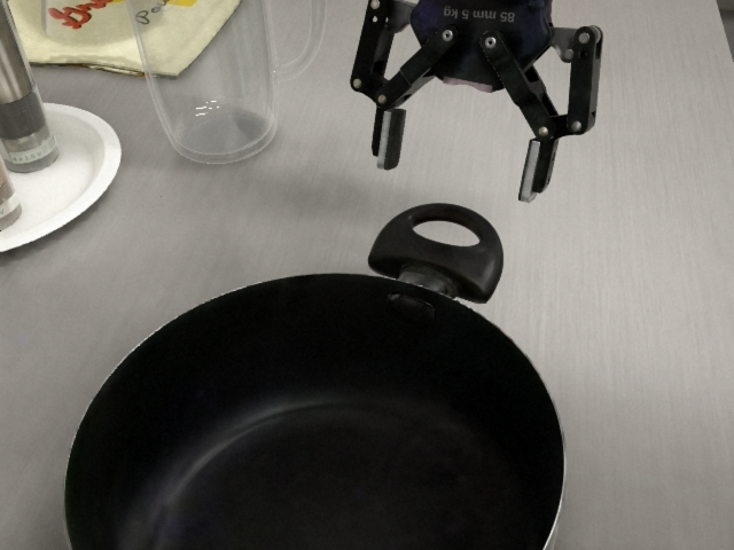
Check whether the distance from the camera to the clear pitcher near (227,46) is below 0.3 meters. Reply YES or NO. NO.
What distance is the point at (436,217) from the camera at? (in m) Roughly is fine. 0.55 meters.
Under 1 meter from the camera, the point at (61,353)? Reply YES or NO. YES.
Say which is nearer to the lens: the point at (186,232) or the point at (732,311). The point at (732,311).
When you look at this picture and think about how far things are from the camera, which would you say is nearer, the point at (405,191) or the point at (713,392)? The point at (713,392).
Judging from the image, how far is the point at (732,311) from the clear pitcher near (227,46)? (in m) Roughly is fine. 0.43 meters.
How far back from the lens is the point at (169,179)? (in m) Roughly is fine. 0.78 meters.
